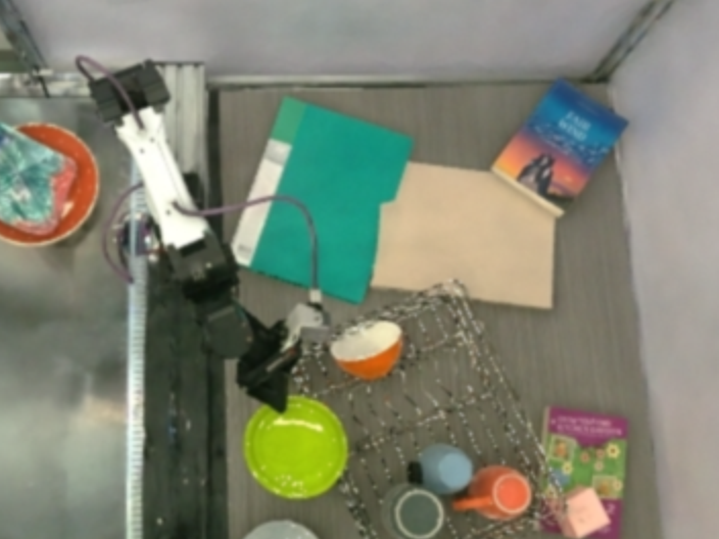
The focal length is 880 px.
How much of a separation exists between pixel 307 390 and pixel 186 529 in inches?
11.58

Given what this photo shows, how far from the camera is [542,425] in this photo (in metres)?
1.490

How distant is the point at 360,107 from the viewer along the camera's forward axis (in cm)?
158.6

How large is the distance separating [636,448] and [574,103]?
1.989 feet

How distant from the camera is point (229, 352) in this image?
110.3 cm

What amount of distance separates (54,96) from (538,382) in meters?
0.978

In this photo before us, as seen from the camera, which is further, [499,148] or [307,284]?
[499,148]

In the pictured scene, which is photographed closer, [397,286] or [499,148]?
[397,286]

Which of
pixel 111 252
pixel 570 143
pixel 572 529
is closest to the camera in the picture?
pixel 572 529

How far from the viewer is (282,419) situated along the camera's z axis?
127.6cm

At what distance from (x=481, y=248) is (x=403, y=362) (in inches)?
9.44

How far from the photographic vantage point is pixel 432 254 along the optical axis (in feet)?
4.994

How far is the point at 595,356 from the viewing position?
60.10 inches

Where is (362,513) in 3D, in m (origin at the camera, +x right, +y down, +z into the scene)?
(0.005, 0.396, 1.426)

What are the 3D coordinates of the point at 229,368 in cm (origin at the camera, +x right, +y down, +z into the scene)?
(-21.7, 16.5, 145.7)

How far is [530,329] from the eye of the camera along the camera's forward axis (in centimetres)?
152.5

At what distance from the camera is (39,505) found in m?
1.374
